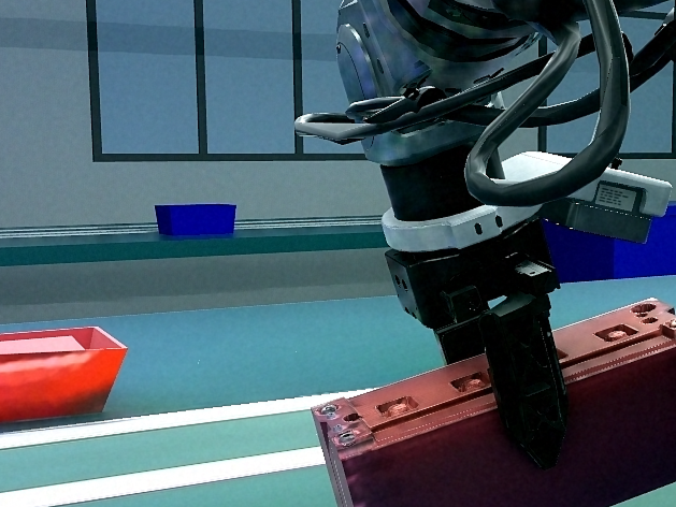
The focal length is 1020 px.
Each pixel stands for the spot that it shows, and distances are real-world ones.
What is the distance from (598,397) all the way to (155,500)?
339 mm

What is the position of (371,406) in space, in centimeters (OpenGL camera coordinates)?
(1.5, -6.7, -44.7)

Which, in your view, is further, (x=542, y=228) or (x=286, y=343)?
(x=286, y=343)

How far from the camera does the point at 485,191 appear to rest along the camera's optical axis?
0.585 ft

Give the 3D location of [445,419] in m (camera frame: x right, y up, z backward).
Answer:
(0.045, -0.069, -0.421)

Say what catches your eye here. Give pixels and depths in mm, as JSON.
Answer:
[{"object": "red bin", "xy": [75, 379], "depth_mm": 872}, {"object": "red rectangular housing", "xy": [660, 409], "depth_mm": 441}]

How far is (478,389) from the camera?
43.6cm

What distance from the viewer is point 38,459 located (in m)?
0.766

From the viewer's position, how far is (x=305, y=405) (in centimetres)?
91.3

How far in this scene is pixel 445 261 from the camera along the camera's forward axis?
0.409 metres

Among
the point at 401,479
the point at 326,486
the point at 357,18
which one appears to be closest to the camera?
the point at 357,18

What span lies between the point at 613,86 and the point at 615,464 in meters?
0.309

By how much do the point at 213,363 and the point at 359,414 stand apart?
702 millimetres

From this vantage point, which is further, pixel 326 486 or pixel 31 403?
pixel 31 403

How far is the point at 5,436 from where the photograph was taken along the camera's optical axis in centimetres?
82.7

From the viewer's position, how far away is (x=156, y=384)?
3.355ft

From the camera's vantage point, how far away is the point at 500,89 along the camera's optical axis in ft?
0.962

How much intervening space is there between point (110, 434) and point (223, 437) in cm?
9.5
